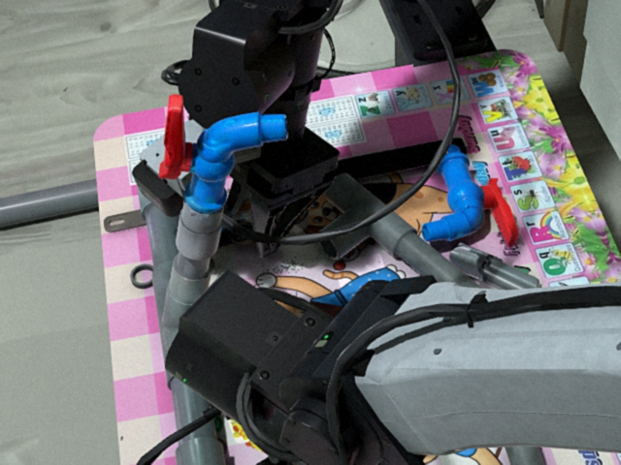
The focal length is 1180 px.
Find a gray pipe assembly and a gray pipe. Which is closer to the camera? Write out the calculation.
Gray pipe assembly: at (189, 247), depth ≈ 76.9 cm
Gray pipe: at (22, 203), depth ≈ 133.1 cm
Depths: 76.9 < 133.1
Answer: gray pipe assembly
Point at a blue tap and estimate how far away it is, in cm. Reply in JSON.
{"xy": [459, 196], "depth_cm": 92.1}
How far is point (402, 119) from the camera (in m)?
1.015
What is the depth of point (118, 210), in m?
0.966
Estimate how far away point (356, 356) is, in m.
0.499
